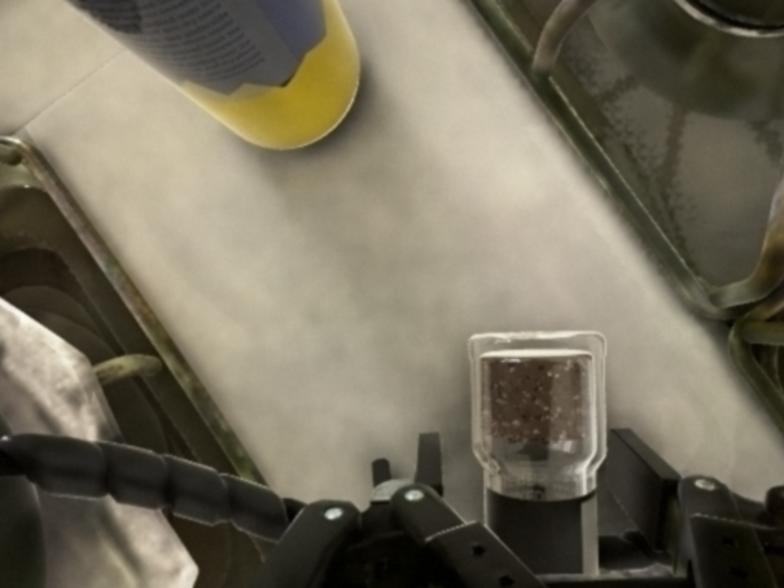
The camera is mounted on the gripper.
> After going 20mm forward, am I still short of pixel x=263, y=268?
yes
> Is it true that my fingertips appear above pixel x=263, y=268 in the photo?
No.
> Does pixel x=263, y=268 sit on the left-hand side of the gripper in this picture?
yes
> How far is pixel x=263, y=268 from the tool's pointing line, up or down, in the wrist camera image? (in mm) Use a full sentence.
In the wrist camera image, the vertical offset of pixel x=263, y=268 from the gripper's pointing line is 61mm up.
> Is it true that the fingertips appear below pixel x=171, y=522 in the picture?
No.
